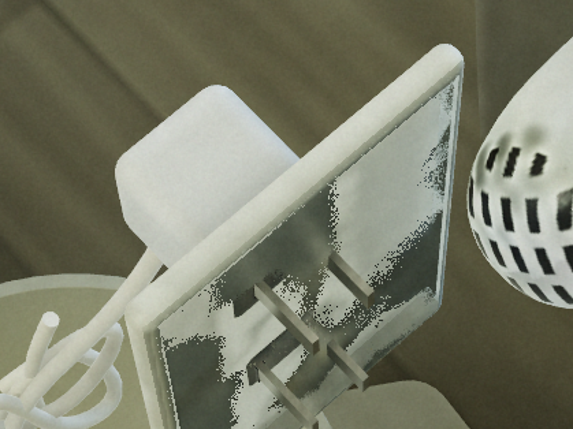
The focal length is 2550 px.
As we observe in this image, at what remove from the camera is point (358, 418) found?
154.9 cm

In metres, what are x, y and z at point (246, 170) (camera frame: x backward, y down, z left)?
(-0.433, -0.008, 0.007)

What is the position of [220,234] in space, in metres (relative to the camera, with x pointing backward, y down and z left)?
(-0.404, 0.003, 0.010)

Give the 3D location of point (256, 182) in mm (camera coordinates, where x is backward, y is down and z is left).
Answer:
(-432, -5, 5)

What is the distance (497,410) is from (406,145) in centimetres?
111.8

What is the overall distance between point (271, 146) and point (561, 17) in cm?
85.9

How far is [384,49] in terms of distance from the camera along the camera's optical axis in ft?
5.39

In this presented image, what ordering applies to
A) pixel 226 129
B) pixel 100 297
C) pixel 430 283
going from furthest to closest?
pixel 100 297, pixel 430 283, pixel 226 129

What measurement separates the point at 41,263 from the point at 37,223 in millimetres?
27

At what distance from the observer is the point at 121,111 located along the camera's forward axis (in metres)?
1.63

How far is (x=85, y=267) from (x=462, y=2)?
0.988 ft

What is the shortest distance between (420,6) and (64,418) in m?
1.12

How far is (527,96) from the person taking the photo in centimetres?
65.8

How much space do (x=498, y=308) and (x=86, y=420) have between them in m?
1.02

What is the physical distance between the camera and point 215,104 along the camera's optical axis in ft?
1.44

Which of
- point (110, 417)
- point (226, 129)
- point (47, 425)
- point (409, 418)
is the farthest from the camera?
point (409, 418)

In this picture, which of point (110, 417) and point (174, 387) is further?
point (110, 417)

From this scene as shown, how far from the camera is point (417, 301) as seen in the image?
521mm

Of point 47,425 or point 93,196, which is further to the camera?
point 93,196

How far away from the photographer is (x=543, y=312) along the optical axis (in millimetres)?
1573

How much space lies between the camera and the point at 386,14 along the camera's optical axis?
1.65m

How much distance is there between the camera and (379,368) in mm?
1562

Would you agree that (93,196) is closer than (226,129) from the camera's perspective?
No
